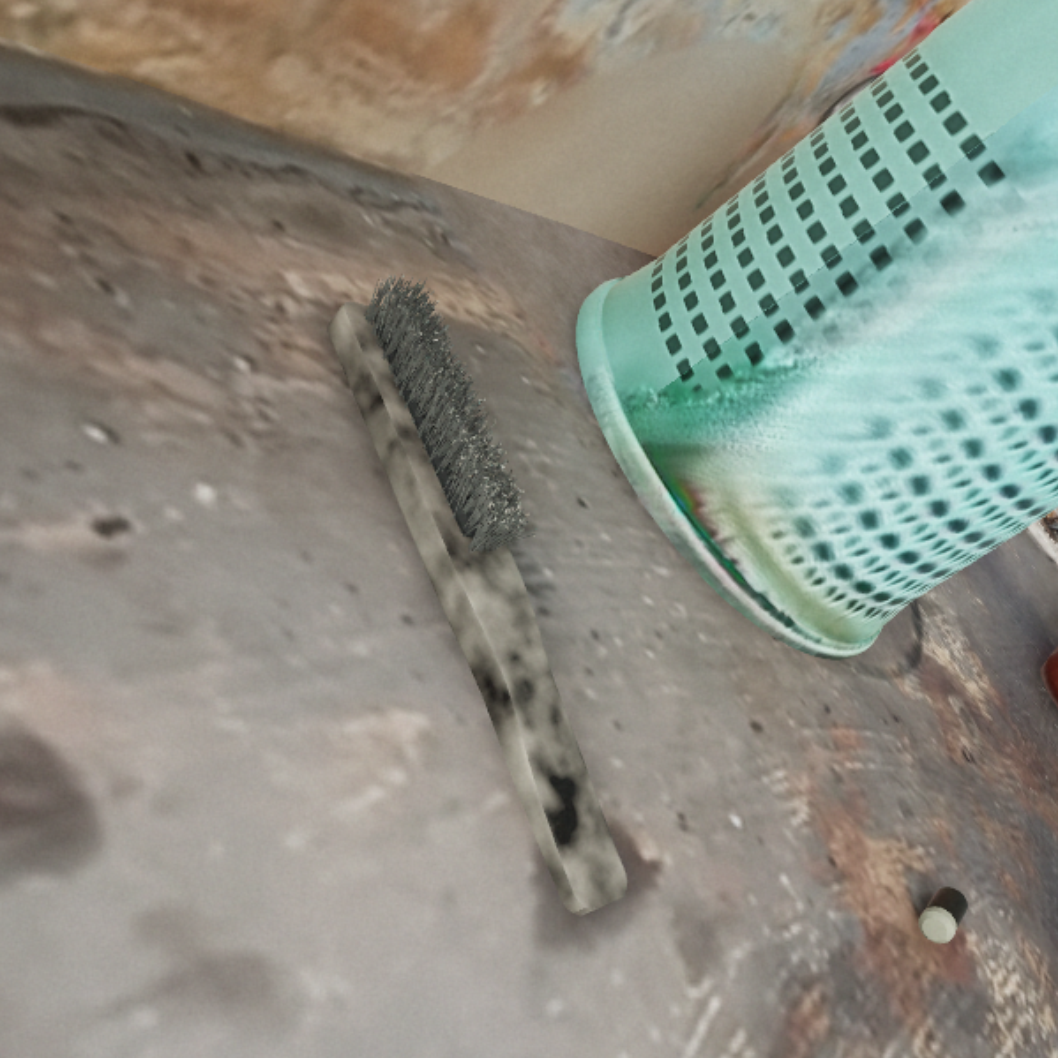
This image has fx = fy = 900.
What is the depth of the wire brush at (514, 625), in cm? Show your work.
Real size ≈ 21.6 cm
Edge pixels: (375, 288), (625, 895)
Apparent size = √((625 − 375)² + (895 − 288)²) = 656 px
Distance from the camera = focal length × real size ÷ apparent size = 900 × 21.6 ÷ 656 = 29.6 cm
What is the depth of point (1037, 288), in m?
0.331
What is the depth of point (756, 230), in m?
0.394
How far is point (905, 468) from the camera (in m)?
0.376
